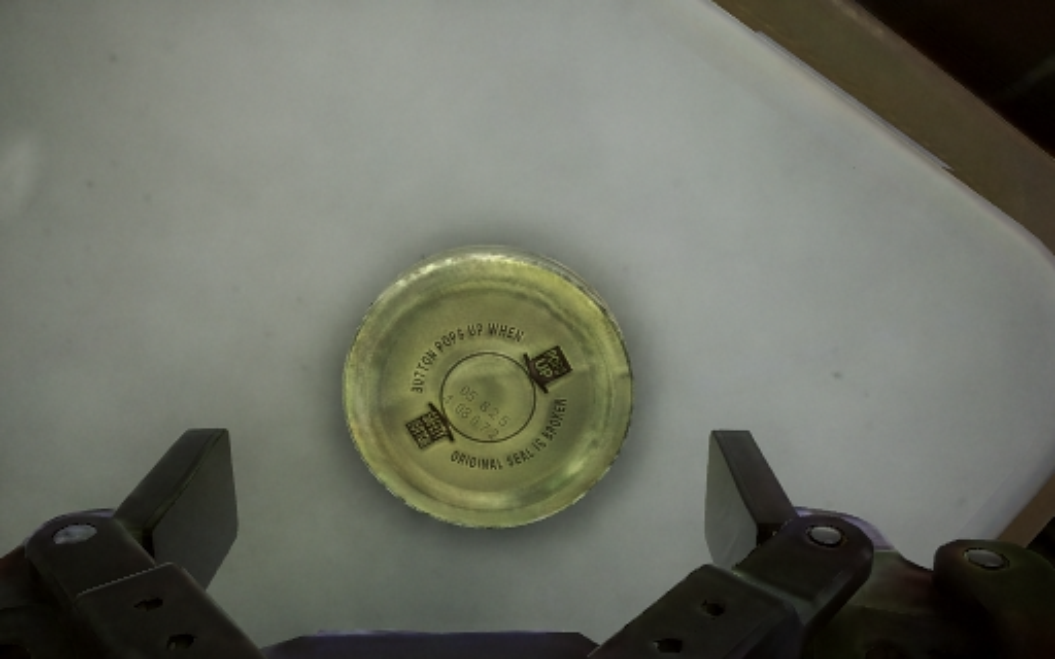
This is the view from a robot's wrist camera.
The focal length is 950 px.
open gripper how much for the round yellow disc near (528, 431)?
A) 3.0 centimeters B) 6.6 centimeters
B) 6.6 centimeters
